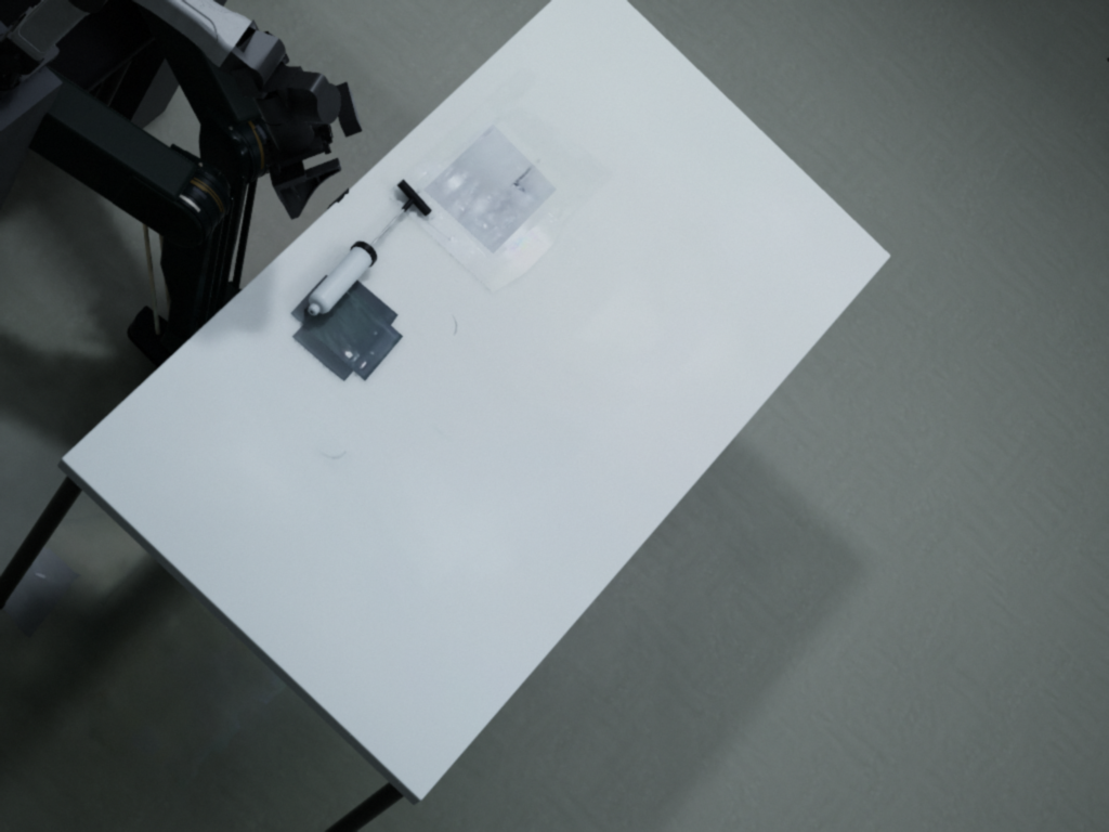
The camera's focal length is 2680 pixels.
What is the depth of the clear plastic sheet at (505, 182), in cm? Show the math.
Physical size ≈ 23.5 cm
Edge pixels: (455, 129), (556, 237)
Size in pixels = √((556 - 455)² + (237 - 129)²) = 148 px
Depth = focal length × physical size / size in pixels = 2680 × 23.5 / 148 = 425.5 cm
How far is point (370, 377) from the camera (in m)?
4.034
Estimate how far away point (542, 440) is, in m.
4.109
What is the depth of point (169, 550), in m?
3.801
